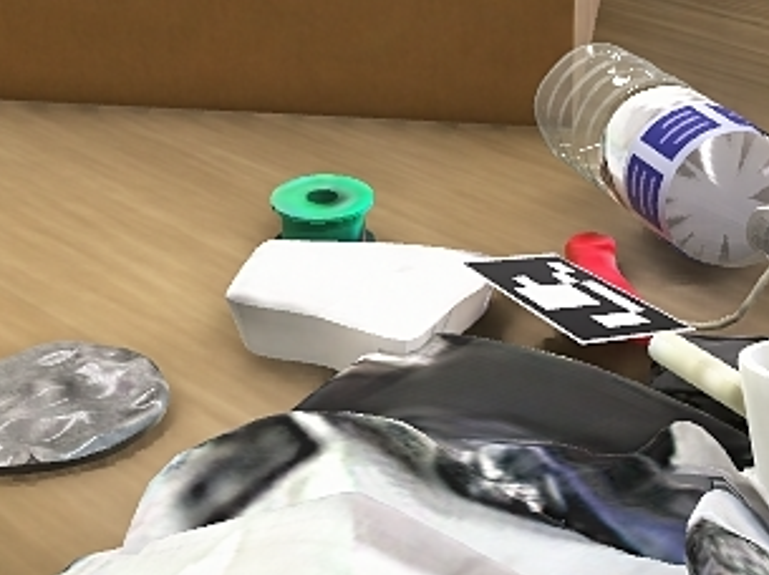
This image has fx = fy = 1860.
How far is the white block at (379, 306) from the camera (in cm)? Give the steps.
Real span ≈ 10.5 cm
Endpoints: (227, 302), (486, 310)
Apparent span = √((486 − 227)² + (310 − 302)²) = 259 px
Depth = focal length × real span ÷ apparent span = 1860 × 10.5 ÷ 259 = 75.4 cm
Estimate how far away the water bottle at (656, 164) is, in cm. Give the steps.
Real span ≈ 5.7 cm
Endpoints: (623, 208), (708, 100)
Apparent span = √((708 − 623)² + (208 − 100)²) = 137 px
Depth = focal length × real span ÷ apparent span = 1860 × 5.7 ÷ 137 = 77.4 cm
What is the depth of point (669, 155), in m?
0.74
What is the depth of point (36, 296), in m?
0.79
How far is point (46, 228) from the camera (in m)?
0.85
